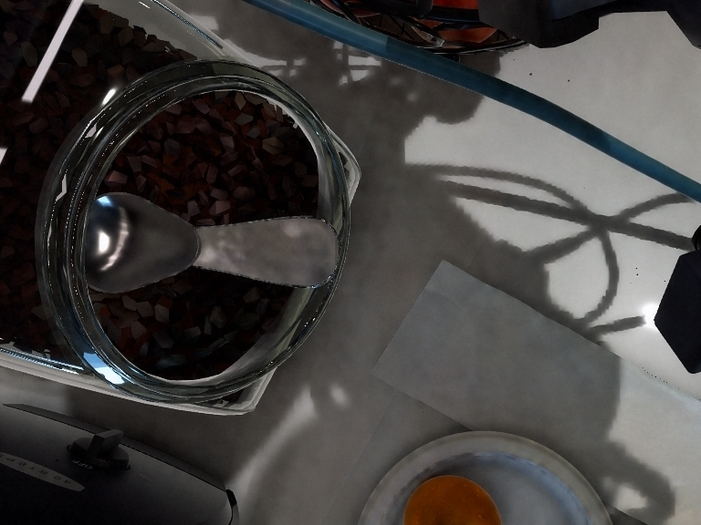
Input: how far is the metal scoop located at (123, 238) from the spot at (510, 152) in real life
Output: Approx. 236 millimetres
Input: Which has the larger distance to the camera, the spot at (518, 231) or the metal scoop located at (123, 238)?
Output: The spot at (518, 231)
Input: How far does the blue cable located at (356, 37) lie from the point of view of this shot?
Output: Approx. 233 millimetres
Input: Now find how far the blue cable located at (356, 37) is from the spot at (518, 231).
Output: Approx. 192 millimetres
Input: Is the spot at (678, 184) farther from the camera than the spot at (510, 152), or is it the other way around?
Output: The spot at (510, 152)
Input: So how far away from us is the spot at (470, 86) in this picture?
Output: Approx. 256 millimetres
